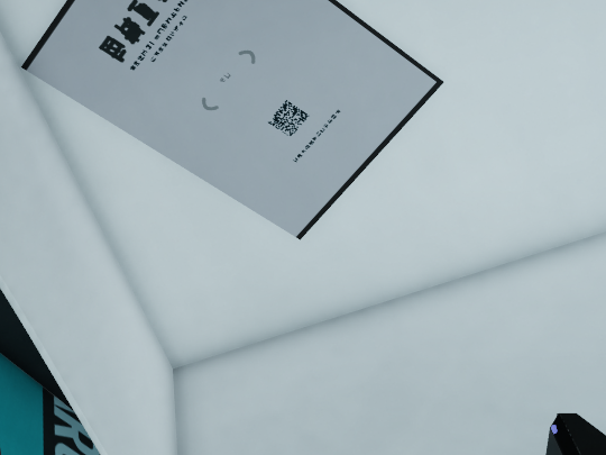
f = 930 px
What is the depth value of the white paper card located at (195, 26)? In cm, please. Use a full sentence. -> In this image, the depth of the white paper card located at (195, 26) is roughly 41.6 cm.
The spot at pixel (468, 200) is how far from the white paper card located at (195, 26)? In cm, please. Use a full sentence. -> The white paper card located at (195, 26) and the spot at pixel (468, 200) sit about 17.5 cm from each other.
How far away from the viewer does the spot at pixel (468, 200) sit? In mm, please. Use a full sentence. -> The distance between the lens and the spot at pixel (468, 200) is 494 mm.
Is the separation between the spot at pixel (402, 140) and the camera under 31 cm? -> no
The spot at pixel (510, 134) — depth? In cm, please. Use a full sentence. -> The distance between the lens and the spot at pixel (510, 134) is 47.4 cm.
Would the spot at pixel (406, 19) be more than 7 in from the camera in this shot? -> yes
